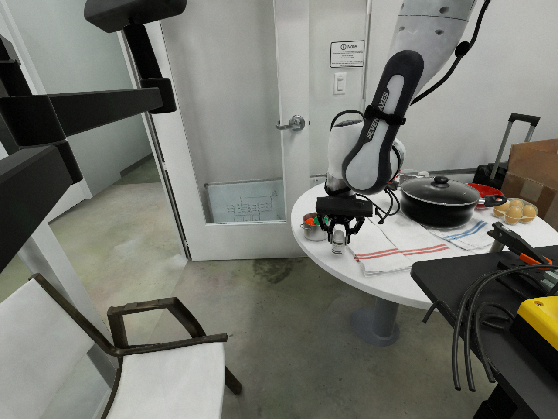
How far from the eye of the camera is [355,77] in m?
1.517

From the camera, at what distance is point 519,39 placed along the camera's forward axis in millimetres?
1419

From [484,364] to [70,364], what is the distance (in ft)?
3.399

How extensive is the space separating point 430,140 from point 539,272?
151.0cm

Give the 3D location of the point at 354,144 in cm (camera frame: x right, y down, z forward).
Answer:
(17.3, -14.9, 57.7)

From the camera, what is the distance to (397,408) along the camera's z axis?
100.9 cm

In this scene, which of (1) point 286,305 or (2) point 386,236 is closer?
(2) point 386,236

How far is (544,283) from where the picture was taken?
37.4 cm

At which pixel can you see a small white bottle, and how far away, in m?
[340, 237], 0.736 m

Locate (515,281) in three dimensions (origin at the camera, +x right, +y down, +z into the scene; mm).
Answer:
(384, 117, 410)

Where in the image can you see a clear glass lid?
(456,190)

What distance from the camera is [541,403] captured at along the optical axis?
0.859 ft

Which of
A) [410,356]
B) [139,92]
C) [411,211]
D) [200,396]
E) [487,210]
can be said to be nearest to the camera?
[139,92]

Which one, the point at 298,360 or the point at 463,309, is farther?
the point at 298,360

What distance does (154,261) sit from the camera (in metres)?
1.962

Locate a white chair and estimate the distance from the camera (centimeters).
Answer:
(163, 379), 80.9 centimeters

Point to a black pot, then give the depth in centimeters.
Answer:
[416,208], 88.4 centimeters

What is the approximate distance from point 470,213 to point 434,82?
1069 mm

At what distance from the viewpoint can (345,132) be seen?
568mm

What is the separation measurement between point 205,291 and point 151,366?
0.799 meters

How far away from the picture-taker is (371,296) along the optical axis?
152.1cm
